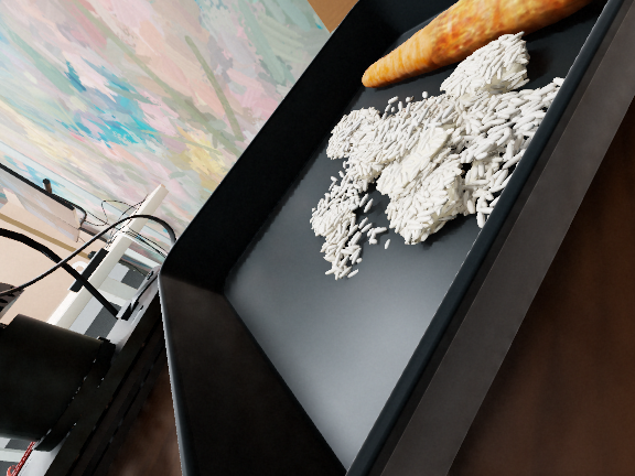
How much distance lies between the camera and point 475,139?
0.097m

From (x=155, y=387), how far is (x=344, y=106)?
0.254 meters

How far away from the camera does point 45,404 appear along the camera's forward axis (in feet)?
0.499

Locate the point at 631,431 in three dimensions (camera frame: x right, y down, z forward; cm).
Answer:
(5.6, 3.5, 5.1)

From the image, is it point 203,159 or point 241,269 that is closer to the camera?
point 241,269

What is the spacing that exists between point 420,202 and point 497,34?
8.8cm

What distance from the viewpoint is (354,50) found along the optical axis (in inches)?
8.90

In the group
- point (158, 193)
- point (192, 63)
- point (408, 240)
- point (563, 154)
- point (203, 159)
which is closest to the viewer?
point (563, 154)

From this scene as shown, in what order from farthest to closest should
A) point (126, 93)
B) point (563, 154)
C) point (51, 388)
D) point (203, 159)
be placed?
point (203, 159) → point (126, 93) → point (51, 388) → point (563, 154)

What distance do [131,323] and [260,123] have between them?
66.6cm

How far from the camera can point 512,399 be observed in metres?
0.064

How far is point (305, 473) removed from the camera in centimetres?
6.8

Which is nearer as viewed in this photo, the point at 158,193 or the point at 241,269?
the point at 241,269

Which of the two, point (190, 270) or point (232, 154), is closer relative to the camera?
point (190, 270)

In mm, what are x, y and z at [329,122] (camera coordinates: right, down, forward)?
(8, -93, 223)

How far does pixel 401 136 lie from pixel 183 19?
68.5 centimetres

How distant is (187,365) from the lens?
0.087 metres

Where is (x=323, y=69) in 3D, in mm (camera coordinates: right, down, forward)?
(4, -132, 216)

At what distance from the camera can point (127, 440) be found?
17.1 centimetres

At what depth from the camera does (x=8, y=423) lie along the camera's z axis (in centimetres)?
14.5

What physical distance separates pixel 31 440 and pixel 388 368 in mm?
220

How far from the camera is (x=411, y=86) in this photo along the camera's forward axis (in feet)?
0.560

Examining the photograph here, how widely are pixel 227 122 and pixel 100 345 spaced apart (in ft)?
2.412
